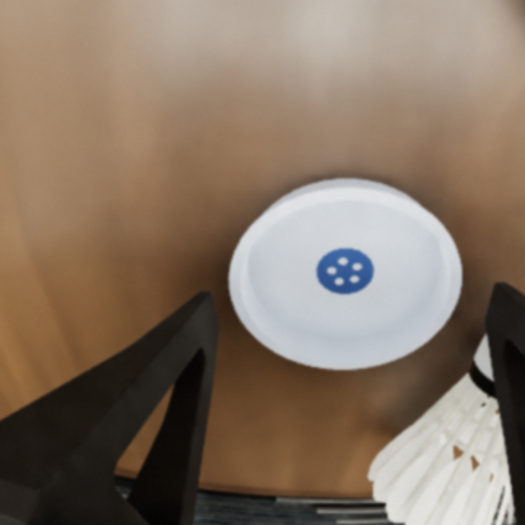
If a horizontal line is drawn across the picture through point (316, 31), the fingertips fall below it.
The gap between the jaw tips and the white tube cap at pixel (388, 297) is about 16 mm.
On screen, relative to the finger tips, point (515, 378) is lower.
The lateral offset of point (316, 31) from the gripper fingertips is 9 mm left.
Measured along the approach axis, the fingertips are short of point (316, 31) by 14 mm.
